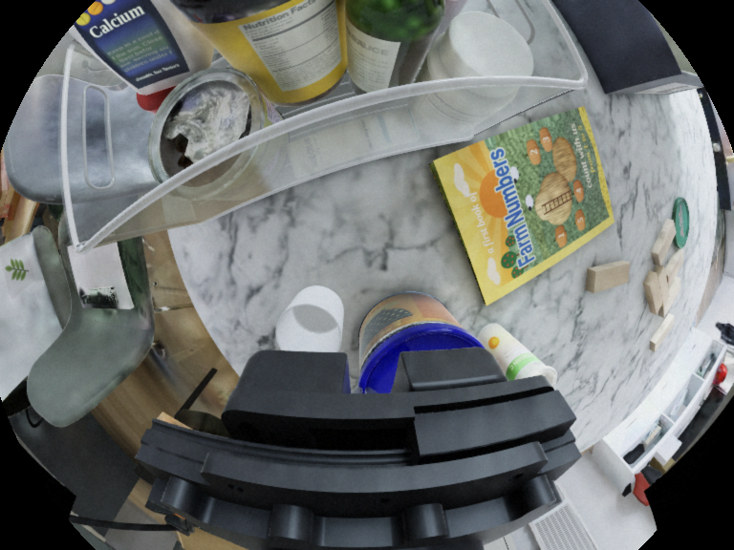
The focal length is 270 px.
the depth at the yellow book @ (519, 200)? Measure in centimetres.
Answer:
Roughly 18.9 centimetres.
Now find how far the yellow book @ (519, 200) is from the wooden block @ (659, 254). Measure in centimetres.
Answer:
Roughly 28.1 centimetres in a straight line.
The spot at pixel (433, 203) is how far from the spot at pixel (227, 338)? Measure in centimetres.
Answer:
About 21.8 centimetres.
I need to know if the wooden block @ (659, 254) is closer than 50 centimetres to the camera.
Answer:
Yes
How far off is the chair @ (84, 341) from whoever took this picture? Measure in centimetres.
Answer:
The camera is 45.1 centimetres from the chair @ (84, 341).
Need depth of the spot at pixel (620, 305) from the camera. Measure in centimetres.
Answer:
23.5 centimetres.
